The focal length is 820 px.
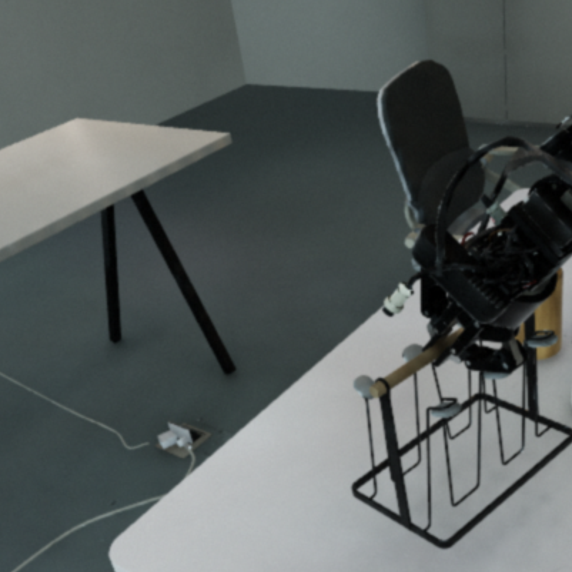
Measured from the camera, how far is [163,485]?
87.08 inches

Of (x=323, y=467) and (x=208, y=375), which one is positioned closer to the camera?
(x=323, y=467)

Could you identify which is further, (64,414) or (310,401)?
(64,414)

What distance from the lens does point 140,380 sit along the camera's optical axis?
2.703 meters

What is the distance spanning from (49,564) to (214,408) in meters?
0.672

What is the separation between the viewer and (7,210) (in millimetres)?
2101

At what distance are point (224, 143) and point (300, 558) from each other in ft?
5.287

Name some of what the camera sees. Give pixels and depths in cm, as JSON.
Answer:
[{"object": "desk", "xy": [90, 156], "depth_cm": 239.9}, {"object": "black wire rack", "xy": [394, 454], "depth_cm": 80.3}]

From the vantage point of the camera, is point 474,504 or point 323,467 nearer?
point 474,504

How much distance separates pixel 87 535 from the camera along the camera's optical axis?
2090 mm

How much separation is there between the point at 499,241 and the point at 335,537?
1.606 ft

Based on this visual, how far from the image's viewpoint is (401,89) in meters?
2.099

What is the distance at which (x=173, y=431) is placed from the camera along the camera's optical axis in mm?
2374

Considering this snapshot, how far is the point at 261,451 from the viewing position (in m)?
1.129

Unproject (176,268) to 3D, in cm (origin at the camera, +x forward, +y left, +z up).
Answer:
(253.4, 33.5, 5.1)

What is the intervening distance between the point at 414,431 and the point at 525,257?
0.555m

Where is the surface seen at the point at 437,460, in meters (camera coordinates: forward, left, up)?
(1.051, -0.198, -0.228)

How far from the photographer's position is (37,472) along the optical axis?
7.733ft
